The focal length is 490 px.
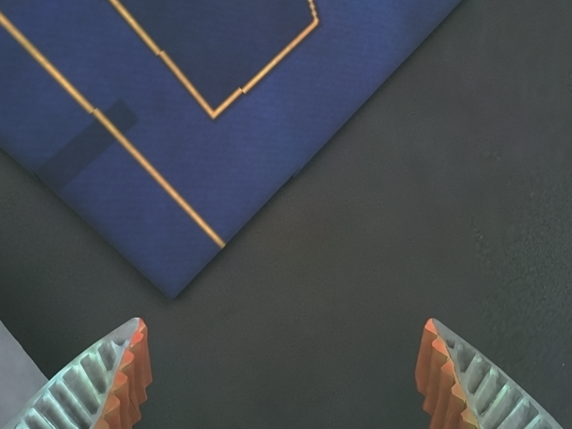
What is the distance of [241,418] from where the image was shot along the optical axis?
224 mm

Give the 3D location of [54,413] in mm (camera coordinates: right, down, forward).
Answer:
(-37, 32, 79)

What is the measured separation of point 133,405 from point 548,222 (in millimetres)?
296

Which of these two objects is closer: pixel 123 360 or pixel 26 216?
pixel 123 360

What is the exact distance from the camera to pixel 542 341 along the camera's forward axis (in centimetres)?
32.3

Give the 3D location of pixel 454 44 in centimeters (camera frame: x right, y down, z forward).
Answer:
(8.9, -8.9, 25.9)

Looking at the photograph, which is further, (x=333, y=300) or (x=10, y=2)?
(x=333, y=300)

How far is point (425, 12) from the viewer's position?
24.1 cm

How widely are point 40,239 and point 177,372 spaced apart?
0.255 ft

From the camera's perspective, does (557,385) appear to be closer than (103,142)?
No

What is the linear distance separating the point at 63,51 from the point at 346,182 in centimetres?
13.1

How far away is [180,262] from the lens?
7.74 inches

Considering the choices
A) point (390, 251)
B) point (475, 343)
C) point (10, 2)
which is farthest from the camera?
point (475, 343)

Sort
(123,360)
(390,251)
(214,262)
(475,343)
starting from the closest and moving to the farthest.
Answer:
1. (123,360)
2. (214,262)
3. (390,251)
4. (475,343)

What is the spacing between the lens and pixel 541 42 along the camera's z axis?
0.956 feet

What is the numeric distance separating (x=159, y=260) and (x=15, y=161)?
0.201 feet

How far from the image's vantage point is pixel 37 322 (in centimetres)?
17.9

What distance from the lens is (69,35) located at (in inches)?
6.66

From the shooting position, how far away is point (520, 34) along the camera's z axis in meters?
0.282

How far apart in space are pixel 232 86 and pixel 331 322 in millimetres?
121

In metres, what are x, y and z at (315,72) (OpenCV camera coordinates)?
(0.013, -0.062, 0.216)

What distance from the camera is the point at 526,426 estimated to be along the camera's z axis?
0.075 meters

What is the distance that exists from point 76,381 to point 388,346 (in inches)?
7.92
